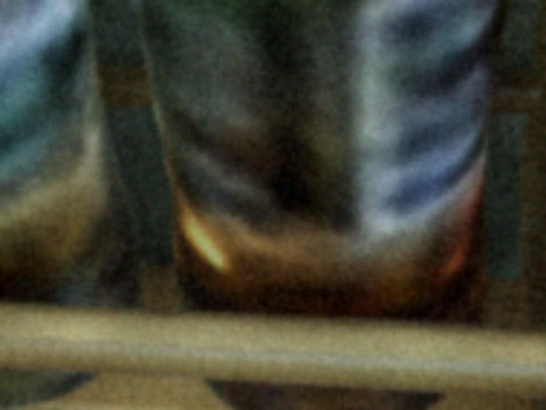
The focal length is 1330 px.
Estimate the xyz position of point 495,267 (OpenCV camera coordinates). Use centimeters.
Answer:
(4.4, 1.2, 26.8)

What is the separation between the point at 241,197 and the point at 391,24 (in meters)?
0.033

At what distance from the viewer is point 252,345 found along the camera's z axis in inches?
6.32

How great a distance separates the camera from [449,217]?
17.5 cm

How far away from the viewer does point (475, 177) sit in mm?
177

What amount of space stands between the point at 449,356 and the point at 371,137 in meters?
0.027

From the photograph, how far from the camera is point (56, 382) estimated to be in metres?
0.202

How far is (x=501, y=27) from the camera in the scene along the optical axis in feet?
0.528

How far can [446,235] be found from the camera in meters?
0.177

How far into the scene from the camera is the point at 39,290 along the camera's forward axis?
189 millimetres

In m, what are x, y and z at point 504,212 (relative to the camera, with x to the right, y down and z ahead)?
(0.043, 0.001, 0.257)

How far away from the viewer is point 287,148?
0.156 meters

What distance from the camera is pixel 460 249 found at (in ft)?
0.599

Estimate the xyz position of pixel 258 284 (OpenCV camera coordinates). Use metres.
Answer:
(-0.002, 0.011, 0.177)
